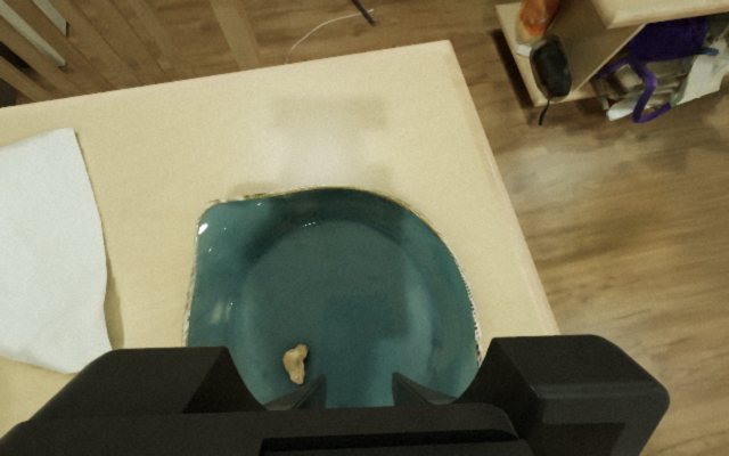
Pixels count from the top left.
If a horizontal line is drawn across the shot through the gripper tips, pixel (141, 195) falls above it.
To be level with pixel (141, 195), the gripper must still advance 0.12 m.
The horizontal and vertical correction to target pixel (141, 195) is 0.18 m to the left and 0.07 m up.
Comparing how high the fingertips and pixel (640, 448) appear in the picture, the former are higher.
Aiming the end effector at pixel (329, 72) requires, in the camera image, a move up.
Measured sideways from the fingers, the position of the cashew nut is 0.04 m to the left.
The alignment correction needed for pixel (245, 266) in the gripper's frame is 0.08 m to the left and 0.03 m up.
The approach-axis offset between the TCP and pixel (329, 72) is 0.20 m.
